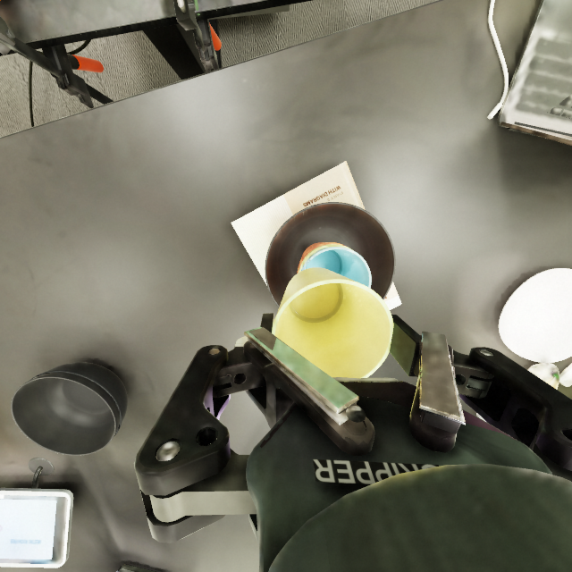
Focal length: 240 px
From the camera's point of view, which is nearer: the black bowl at (95,422) or point (492,79)?
point (492,79)
Give me the difference in range between point (137,540) and point (130,345), the first being farther. I need it in cm.
17.4
Camera-wise, point (276,32) or point (20,29), which is closer?
point (20,29)
From where this photo was taken, how far away is point (23,449)? I need it in cm.
53.3
Compute the depth of point (215,235) in camera coordinates. I need it in cm.
40.4
